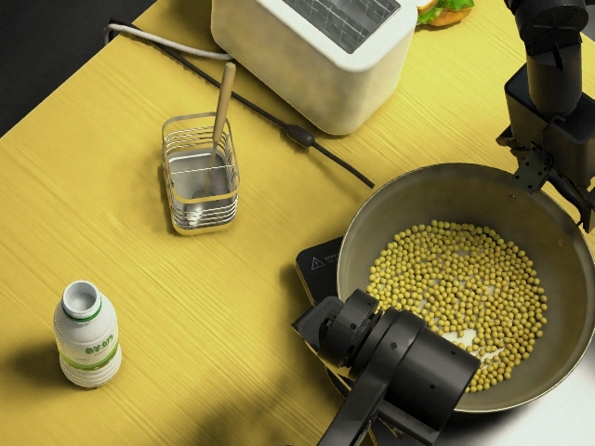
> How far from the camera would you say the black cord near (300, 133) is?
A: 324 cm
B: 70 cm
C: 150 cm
C: 150 cm
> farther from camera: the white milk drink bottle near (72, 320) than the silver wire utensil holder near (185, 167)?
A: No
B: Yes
A: No
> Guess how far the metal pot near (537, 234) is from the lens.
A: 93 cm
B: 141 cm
B: 141 cm
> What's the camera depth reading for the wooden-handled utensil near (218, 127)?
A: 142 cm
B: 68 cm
A: 142 cm
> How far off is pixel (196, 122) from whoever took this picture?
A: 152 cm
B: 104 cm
A: 152 cm
